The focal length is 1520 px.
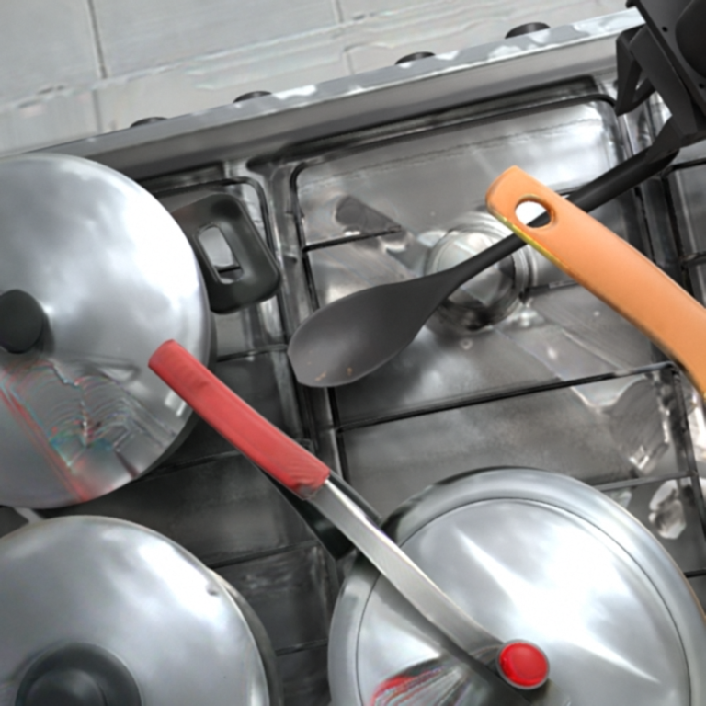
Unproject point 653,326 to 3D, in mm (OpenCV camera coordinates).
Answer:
(173, -15, 879)

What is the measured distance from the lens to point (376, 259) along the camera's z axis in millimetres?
1041

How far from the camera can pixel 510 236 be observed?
979 millimetres

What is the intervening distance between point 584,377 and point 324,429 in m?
0.177

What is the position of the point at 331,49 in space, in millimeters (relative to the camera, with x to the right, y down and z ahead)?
(-29, -402, 2012)

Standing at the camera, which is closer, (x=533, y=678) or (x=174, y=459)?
(x=533, y=678)

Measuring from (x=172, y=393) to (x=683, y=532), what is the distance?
13.49 inches

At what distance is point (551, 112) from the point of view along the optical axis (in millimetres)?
1041

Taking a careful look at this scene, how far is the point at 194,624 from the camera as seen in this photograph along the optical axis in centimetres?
84.9

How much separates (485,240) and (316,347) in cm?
13.5

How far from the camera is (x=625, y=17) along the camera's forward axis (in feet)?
3.414

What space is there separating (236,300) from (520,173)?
0.184 metres

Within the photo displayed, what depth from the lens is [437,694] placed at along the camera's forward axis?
76.6cm

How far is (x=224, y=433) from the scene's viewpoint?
80.0cm

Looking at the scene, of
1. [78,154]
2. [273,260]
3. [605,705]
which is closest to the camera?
[605,705]

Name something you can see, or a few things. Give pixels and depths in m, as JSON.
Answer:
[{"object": "silver pressure cooker", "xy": [440, 493], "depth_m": 0.796}, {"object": "silver cookware", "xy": [515, 585], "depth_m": 0.776}, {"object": "dark cooking utensil", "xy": [364, 343], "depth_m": 0.984}]

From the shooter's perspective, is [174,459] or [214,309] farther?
[174,459]

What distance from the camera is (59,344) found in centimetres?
90.6
